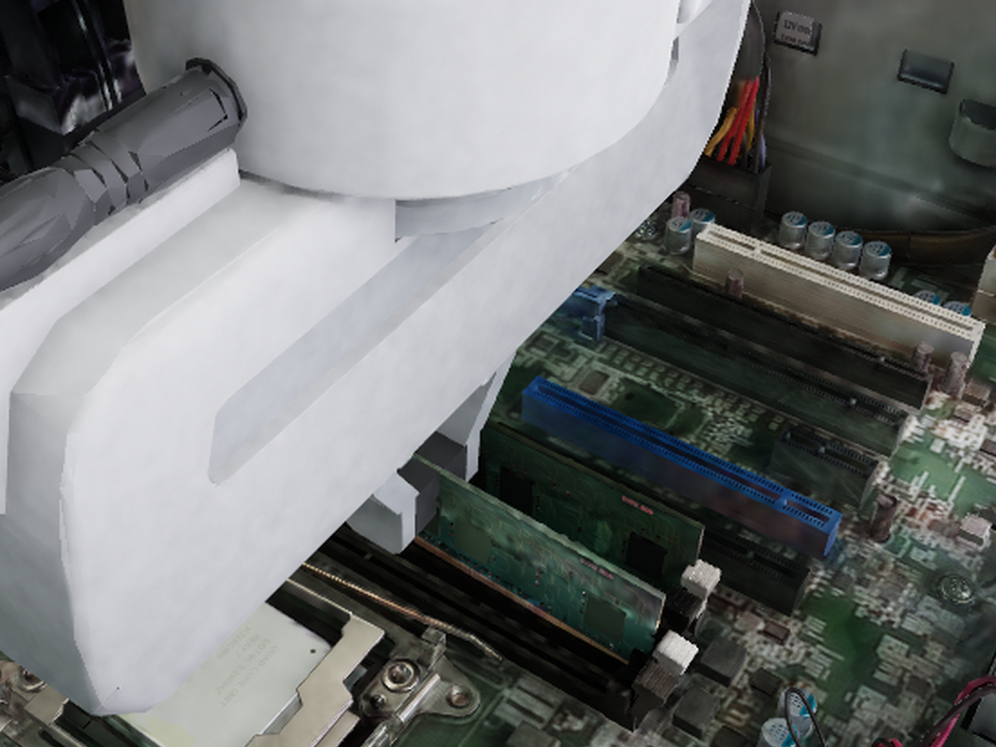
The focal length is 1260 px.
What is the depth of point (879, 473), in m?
0.328
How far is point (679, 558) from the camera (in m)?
0.286
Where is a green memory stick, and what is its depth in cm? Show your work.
Position in the image: (547, 560)
Edges: (436, 507), (654, 634)
Size in the image = sqrt((654 - 436)^2 + (634 - 507)^2) = 252 px
True size ≈ 5.8 cm
Depth = focal length * true size / size in the image = 1260 * 5.8 / 252 = 29.0 cm
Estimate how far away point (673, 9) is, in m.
0.189
